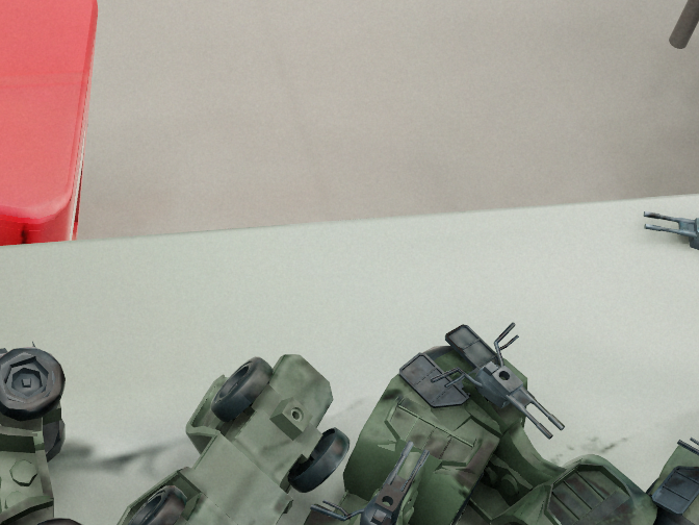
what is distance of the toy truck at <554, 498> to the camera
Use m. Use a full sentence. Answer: The scene depth at the toy truck at <554, 498> is 1.71 m.
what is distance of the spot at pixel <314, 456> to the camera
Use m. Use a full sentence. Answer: The scene depth at the spot at pixel <314, 456> is 1.68 m.
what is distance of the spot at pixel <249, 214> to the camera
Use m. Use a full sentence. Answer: The scene depth at the spot at pixel <249, 214> is 2.80 m.
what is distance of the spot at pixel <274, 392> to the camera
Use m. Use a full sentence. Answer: The scene depth at the spot at pixel <274, 392> is 1.67 m.
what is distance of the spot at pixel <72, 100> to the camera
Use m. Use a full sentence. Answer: The scene depth at the spot at pixel <72, 100> is 2.24 m.
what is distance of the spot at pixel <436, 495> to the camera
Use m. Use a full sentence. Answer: The scene depth at the spot at pixel <436, 495> is 1.70 m.
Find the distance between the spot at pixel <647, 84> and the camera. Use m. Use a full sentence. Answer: The spot at pixel <647, 84> is at a depth of 3.04 m.
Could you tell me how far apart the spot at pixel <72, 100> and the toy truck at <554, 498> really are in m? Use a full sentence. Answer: A string stretched from the spot at pixel <72, 100> to the toy truck at <554, 498> would measure 0.69 m.
